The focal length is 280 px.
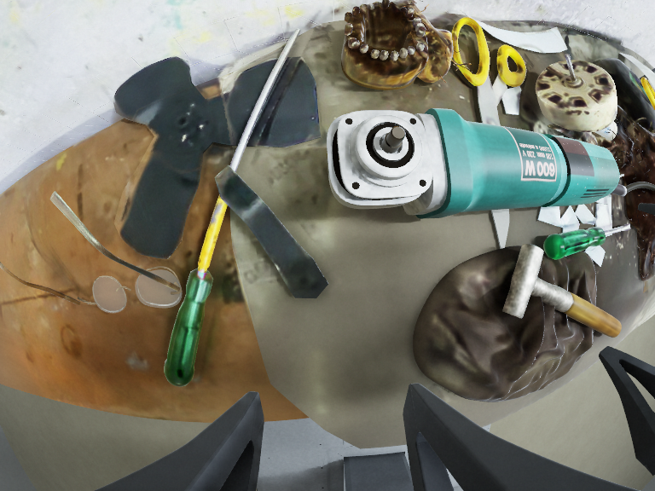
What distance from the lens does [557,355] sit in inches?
8.16

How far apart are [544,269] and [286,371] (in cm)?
26.2

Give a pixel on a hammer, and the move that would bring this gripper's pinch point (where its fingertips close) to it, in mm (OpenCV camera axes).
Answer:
[521, 287], offset (159, -13, 119)

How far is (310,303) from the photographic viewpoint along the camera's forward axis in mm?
236

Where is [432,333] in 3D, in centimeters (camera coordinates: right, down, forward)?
(9.0, 7.5, 22.2)

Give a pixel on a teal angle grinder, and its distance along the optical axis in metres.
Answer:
(487, 163), 0.161 metres

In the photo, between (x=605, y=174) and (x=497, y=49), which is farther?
(x=497, y=49)

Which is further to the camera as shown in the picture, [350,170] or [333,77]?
[333,77]

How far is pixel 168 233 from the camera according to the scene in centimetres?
21.8

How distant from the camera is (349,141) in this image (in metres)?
0.159

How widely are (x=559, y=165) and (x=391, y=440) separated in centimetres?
31.1

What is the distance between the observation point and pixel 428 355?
0.730 ft

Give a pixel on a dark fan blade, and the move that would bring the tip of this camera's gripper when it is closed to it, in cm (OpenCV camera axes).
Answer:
(146, 203), offset (-17.4, -8.8, 15.4)

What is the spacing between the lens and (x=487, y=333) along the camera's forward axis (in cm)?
21.2

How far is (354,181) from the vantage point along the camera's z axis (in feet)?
0.520

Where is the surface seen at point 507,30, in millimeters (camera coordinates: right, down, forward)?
(232, -278, 239)

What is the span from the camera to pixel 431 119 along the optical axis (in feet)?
0.538

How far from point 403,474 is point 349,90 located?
0.580 meters

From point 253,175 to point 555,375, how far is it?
1.296 ft

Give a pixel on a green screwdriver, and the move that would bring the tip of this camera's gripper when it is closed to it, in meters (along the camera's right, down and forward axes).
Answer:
(187, 351), offset (-0.122, 0.043, 0.135)

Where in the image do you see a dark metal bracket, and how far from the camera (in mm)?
(238,191), 215 mm

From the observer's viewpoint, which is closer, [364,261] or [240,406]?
[240,406]
